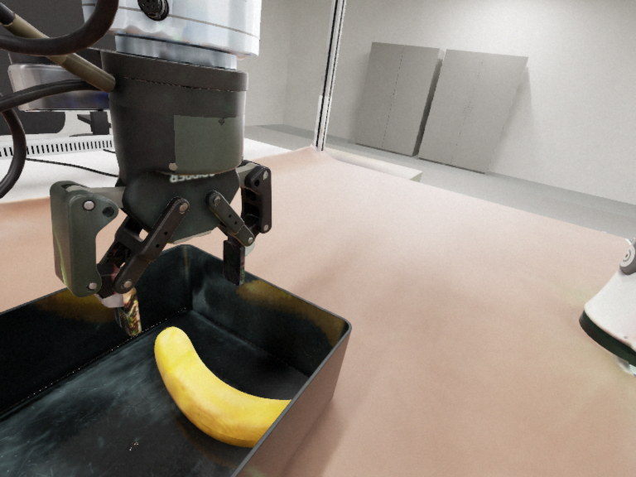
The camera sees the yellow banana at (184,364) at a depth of 0.318 metres.
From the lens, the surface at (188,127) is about 0.174 metres away.
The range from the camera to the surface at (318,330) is 0.347 metres.
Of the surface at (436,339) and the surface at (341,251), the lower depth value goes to the surface at (436,339).
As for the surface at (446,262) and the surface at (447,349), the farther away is the surface at (446,262).
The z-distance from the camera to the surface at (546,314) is 0.570 metres.
